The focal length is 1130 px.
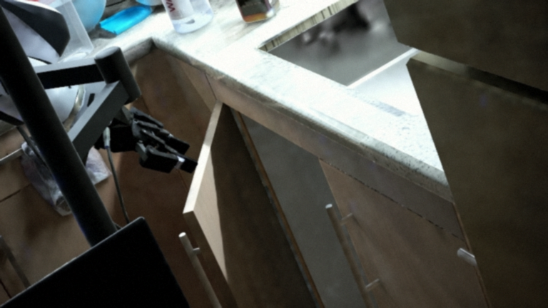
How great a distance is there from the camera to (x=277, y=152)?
2.17 metres

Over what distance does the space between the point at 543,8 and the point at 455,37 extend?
0.12 metres

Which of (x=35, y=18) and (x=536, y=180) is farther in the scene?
(x=35, y=18)

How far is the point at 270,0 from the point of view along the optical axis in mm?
2021

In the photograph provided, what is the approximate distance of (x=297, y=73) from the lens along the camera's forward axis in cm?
176.6

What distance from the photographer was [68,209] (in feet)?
7.34

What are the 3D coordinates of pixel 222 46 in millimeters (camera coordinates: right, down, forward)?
(-91, -189, 1994)

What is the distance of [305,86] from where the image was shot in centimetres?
171.1

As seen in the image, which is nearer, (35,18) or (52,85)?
(52,85)

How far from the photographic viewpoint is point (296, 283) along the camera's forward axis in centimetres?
220.7

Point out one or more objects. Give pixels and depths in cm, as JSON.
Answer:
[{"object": "cabinet door", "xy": [262, 269], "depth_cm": 201.6}, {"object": "blue slab", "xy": [115, 27], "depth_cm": 231.6}]

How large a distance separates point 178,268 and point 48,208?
320 millimetres

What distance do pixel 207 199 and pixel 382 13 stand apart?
19.19 inches

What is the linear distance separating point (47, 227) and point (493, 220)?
1.51 metres

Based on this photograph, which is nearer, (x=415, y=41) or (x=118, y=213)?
(x=415, y=41)

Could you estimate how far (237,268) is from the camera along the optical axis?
6.151 feet

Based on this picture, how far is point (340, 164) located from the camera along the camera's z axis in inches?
65.69

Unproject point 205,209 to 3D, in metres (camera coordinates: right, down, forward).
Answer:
(-0.109, 0.088, 1.801)
